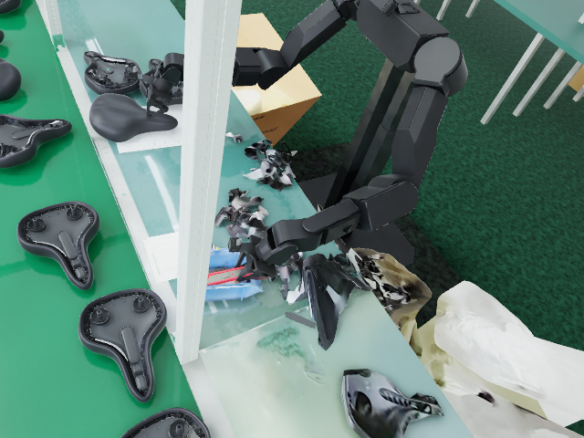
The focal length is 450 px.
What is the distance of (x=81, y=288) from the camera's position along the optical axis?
3.563 ft

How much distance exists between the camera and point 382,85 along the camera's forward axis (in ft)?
4.982

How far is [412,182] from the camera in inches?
45.52

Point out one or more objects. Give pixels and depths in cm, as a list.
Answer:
- bicycle seat [64,231]: 114.7 cm
- black folded sheet [331,297]: 118.7 cm
- blue plastic bin [253,286]: 113.6 cm
- glossy tapered shell [375,395]: 105.2 cm
- metal frame post [210,106]: 49.8 cm
- upright seat [129,115]: 142.4 cm

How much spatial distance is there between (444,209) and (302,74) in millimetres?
1175

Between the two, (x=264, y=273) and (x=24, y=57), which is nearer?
(x=264, y=273)

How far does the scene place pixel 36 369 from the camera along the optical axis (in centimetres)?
97.2

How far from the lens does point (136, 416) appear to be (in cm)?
95.4

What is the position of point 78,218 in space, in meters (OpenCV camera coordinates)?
(-0.556, -0.001, 1.176)

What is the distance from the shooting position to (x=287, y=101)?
2041 millimetres

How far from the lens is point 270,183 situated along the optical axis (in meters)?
1.444

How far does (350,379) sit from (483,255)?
5.660 ft

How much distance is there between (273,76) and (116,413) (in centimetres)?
107.0

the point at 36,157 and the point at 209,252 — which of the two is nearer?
the point at 209,252

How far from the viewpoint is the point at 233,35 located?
444mm

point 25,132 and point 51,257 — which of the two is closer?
point 51,257

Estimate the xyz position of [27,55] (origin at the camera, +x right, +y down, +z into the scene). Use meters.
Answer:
(-0.947, -0.587, 1.625)

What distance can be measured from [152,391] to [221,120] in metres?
0.687
